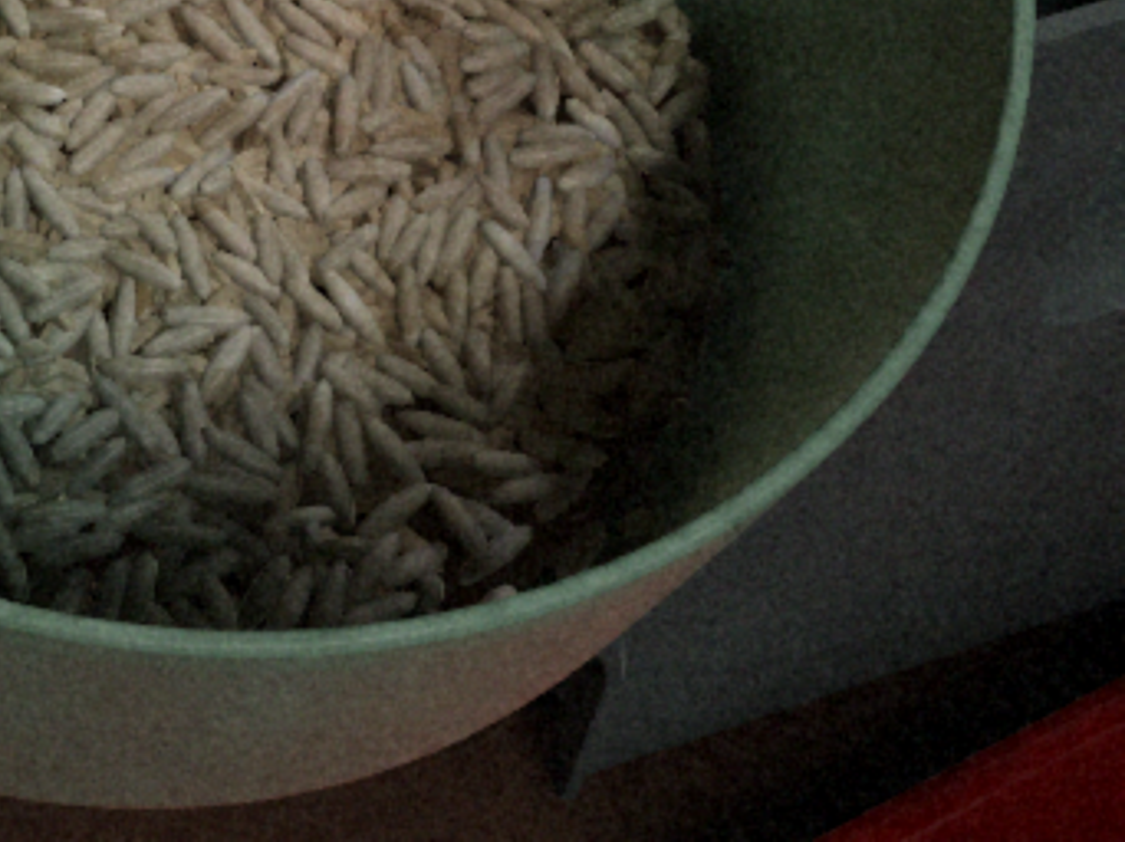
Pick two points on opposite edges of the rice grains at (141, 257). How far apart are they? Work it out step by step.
Physical size ≈ 2.6 cm
Edges: (76, 414), (214, 85)
Size in the image = √((214 - 76)² + (414 - 85)²) = 357 px
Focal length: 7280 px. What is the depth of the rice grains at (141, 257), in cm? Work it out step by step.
Distance from the camera = focal length × physical size / size in the image = 7280 × 2.6 / 357 = 53.0 cm
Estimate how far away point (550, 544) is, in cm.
52.3
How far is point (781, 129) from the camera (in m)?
0.531
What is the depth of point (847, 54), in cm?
52.3
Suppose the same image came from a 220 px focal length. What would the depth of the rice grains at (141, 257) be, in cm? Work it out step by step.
Distance from the camera = focal length × physical size / size in the image = 220 × 2.6 / 357 = 1.6 cm
